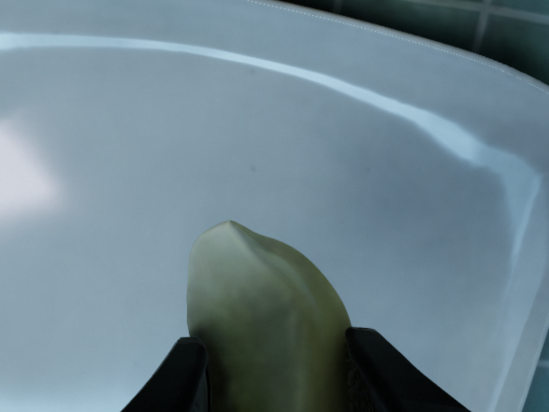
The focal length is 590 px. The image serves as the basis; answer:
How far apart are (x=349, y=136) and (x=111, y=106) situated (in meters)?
0.074

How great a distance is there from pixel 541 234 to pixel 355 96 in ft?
0.241

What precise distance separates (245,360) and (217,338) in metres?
0.011

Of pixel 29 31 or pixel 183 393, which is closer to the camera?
pixel 183 393

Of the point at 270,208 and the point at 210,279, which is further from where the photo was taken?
the point at 270,208

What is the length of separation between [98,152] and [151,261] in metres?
0.038

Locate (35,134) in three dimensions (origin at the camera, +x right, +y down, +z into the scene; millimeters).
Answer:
(-72, -21, 174)

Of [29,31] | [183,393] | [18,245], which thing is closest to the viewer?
[183,393]

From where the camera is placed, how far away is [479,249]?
0.201 metres

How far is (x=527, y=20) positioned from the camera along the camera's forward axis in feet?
0.622

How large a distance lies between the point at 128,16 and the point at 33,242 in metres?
0.076

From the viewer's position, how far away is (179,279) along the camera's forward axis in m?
0.191

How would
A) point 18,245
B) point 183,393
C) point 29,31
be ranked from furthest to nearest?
point 18,245, point 29,31, point 183,393

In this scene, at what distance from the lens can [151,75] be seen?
17.4cm

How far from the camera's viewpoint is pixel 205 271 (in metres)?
0.104

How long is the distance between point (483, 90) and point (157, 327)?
126mm

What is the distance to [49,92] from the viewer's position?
171 millimetres

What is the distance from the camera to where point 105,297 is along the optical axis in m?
0.190

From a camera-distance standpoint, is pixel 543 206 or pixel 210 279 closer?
pixel 210 279

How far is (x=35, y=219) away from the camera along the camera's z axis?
0.181 metres

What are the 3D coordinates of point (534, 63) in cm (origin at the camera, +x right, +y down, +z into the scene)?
(8.4, -4.6, 19.4)

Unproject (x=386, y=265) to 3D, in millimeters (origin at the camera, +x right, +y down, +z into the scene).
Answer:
(38, 20, 201)

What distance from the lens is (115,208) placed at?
0.600ft
